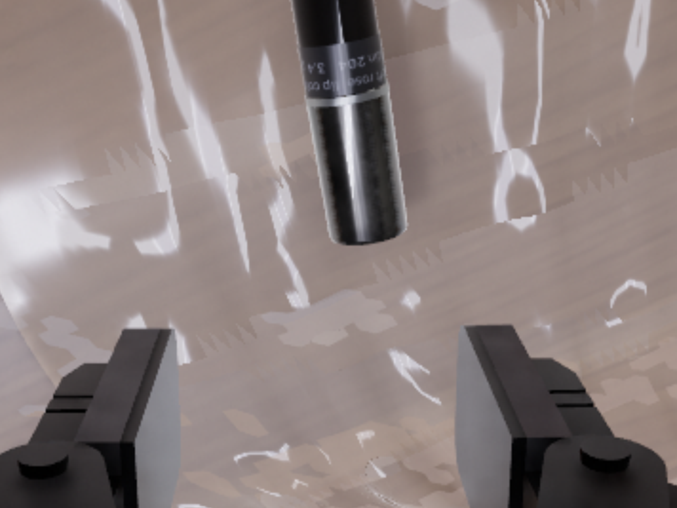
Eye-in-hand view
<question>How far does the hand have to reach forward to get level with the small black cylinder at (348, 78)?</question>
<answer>About 10.2 cm, forward only.</answer>
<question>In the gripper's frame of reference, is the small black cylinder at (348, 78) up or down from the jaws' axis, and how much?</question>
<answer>The gripper should go 2.9 cm up.</answer>
